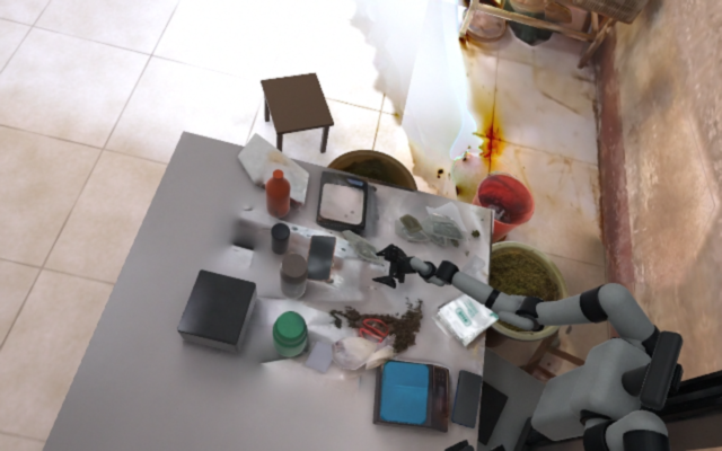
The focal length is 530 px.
### The black box located at (226,314) is how far from the camera? Round it.
Approximately 1.6 metres.

### The green flask located at (283,341) is how far from the camera? Round it.
Approximately 1.5 metres.

### Point (197,290) is how far from the camera? Round it.
Approximately 1.6 metres.

### The scale located at (344,182) is how far from the camera? Round it.
Approximately 2.0 metres.

### The wooden stool located at (284,95) is how far from the camera? Round it.
Approximately 2.4 metres.

